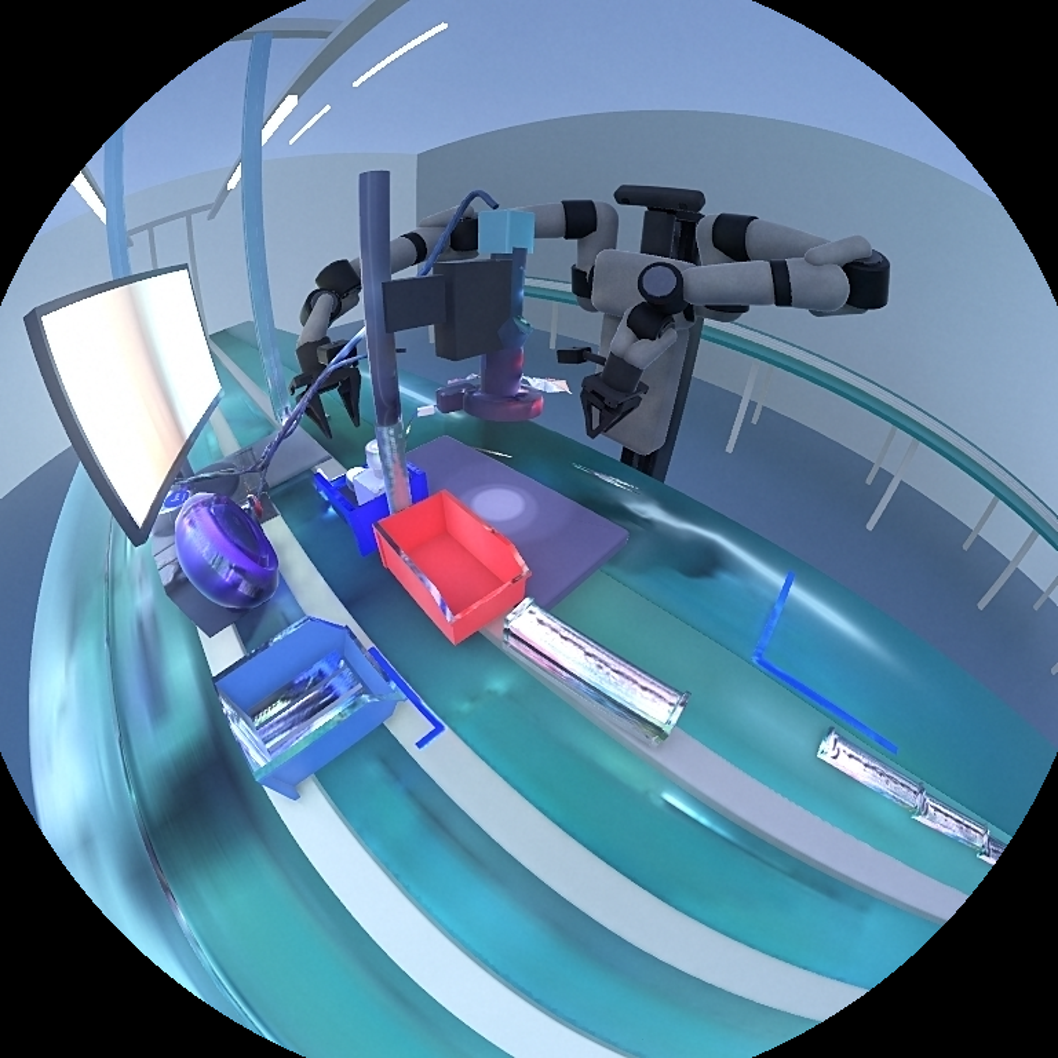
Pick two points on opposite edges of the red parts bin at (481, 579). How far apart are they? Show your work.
True span ≈ 12.0 cm
Edges: (410, 594), (489, 524)
Apparent span = √((489 - 410)² + (594 - 524)²) = 106 px
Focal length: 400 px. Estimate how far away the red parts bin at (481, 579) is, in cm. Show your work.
Depth = focal length · true span / apparent span = 400 · 12.0 / 106 = 45.3 cm
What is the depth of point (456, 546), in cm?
50.9
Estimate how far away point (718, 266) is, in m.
0.385
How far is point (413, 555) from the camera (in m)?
0.492
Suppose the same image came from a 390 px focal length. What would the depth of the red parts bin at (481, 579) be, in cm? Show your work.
Depth = focal length · true span / apparent span = 390 · 12.0 / 106 = 44.2 cm
